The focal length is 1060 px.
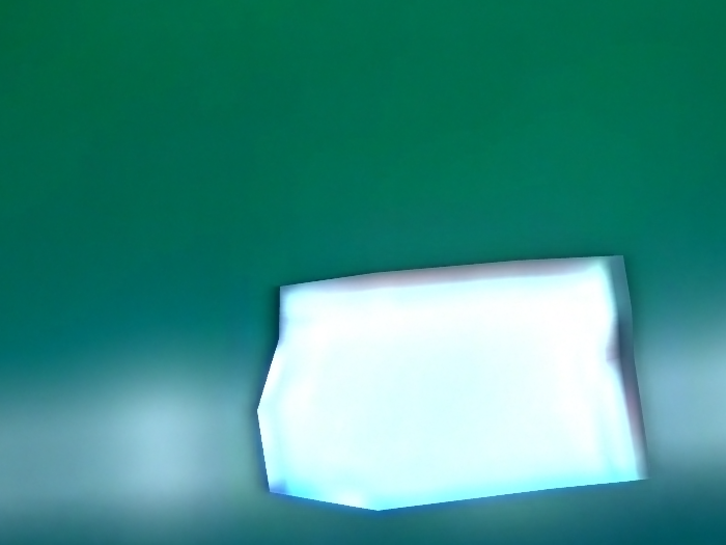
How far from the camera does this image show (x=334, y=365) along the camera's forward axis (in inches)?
5.82

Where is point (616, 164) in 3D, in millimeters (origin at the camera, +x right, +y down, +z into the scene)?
(36, -16, 153)

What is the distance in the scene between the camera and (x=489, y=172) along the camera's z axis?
152 mm

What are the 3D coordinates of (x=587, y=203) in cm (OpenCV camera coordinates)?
(3.2, -1.0, 15.3)

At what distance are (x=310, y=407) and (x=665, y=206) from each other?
5.8 centimetres

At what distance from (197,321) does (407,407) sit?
0.032m

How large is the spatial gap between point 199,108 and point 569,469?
7.3 centimetres

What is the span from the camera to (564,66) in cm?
15.3

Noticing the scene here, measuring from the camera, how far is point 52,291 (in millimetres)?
148

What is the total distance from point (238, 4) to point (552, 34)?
0.150 feet

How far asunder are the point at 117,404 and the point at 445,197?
5.5cm

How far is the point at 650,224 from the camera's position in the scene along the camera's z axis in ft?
0.502

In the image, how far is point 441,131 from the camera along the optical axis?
152 mm

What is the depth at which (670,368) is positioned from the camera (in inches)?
6.00

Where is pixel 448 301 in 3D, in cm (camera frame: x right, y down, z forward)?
(1.2, 0.4, 14.9)

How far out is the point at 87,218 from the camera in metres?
0.148

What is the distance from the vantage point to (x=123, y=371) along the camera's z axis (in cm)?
14.8

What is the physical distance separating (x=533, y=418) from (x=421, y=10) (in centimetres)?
6.0
